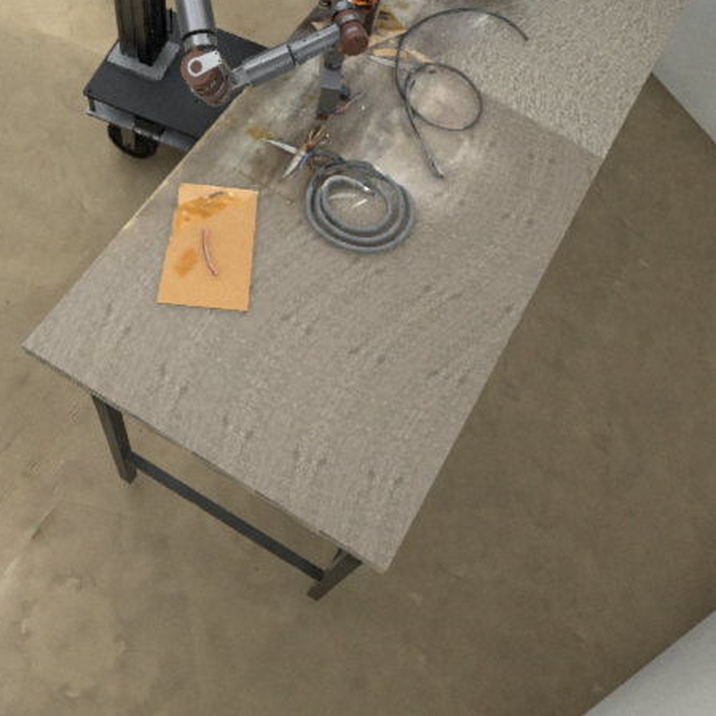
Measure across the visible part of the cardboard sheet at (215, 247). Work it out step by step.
Physical span ≈ 18.4 cm
Endpoints: (167, 242), (251, 251)
Span in the image = √((251 - 167)² + (251 - 242)²) = 84 px
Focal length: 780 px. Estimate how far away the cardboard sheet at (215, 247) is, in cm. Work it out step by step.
Depth = focal length × physical span / span in the image = 780 × 18.4 / 84 = 170.9 cm
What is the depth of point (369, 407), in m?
1.618
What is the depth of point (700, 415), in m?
2.816
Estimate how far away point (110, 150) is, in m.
2.906
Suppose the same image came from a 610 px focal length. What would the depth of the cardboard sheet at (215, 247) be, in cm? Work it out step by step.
Depth = focal length × physical span / span in the image = 610 × 18.4 / 84 = 133.6 cm
